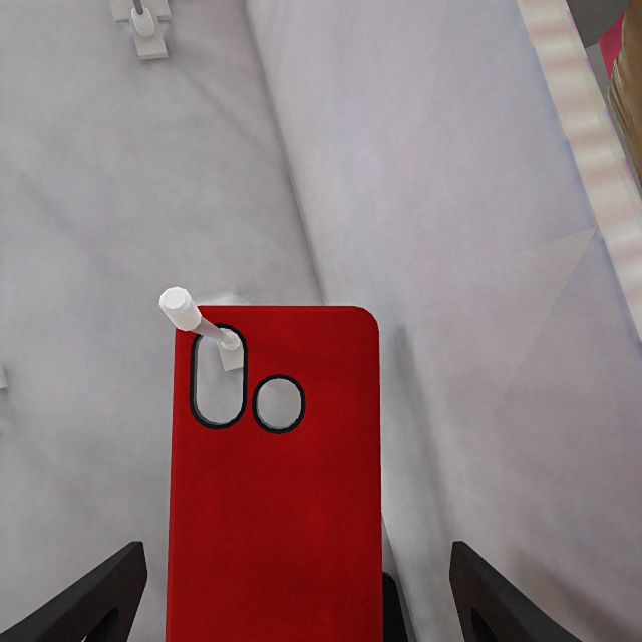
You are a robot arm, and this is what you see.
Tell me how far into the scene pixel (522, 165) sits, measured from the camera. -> 3.0 inches
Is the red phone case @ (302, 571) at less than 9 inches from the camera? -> yes
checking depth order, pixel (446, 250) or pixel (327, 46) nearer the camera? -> pixel (446, 250)
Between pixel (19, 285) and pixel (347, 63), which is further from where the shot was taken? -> pixel (19, 285)
